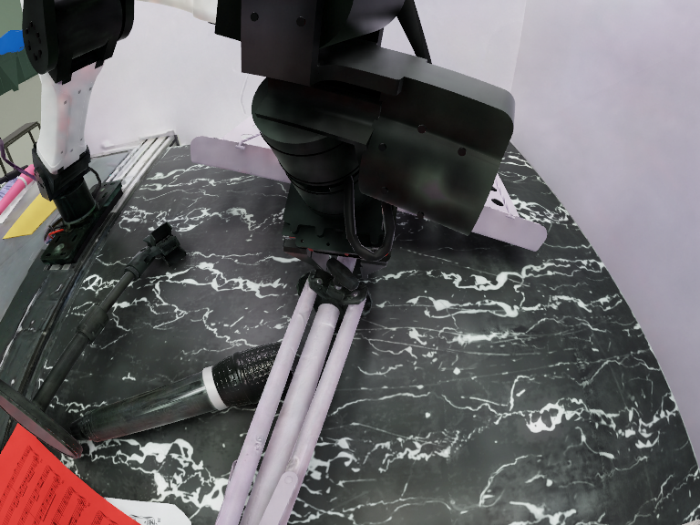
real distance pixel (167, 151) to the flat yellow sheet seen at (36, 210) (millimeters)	312
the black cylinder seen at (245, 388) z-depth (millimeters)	251
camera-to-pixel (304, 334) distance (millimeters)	332
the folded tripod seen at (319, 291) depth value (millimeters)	295
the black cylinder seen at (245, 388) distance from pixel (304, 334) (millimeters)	94
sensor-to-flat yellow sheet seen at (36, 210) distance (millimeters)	509
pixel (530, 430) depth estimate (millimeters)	254
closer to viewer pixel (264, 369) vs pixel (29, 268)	pixel (264, 369)
